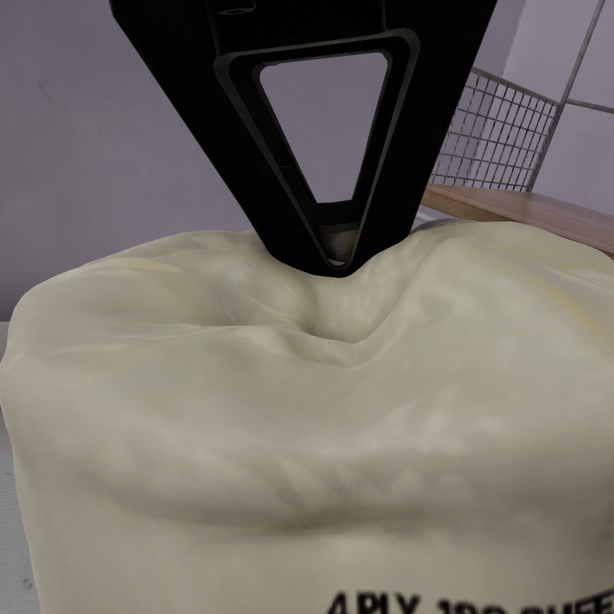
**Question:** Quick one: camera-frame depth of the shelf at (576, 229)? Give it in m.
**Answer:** Approximately 0.305 metres

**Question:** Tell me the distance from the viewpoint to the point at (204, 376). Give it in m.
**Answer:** Approximately 0.078 metres

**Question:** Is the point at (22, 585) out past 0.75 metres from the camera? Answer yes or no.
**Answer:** No

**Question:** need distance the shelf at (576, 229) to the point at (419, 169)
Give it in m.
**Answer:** Approximately 0.219 metres

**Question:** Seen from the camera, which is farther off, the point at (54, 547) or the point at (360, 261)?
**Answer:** The point at (360, 261)

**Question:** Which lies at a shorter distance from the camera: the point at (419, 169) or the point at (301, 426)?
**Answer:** The point at (301, 426)

